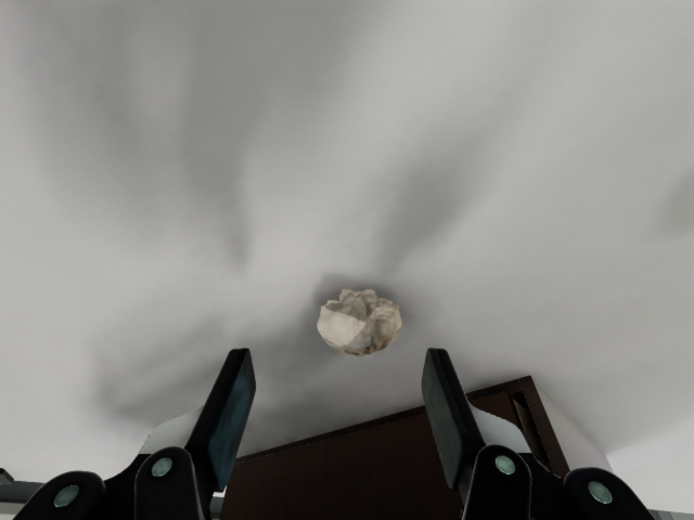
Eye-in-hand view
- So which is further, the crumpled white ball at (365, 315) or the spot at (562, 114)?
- the crumpled white ball at (365, 315)
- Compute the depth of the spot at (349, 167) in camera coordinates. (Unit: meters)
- 0.119 m
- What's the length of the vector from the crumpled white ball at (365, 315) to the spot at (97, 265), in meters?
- 0.130 m
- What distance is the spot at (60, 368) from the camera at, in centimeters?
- 22.9 cm
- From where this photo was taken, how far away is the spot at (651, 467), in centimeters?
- 43.1 cm
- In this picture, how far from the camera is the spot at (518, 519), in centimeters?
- 6.7 cm
